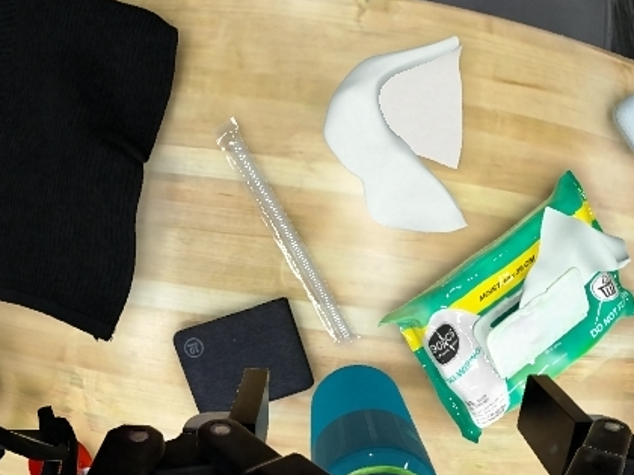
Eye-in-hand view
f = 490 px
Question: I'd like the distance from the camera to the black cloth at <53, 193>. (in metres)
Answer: 0.409

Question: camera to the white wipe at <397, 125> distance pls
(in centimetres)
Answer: 44.5

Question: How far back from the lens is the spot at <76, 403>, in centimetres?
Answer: 46.8

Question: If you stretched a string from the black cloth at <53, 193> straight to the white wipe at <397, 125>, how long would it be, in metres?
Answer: 0.329

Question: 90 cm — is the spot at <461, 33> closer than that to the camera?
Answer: Yes

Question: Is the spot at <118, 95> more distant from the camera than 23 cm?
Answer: Yes

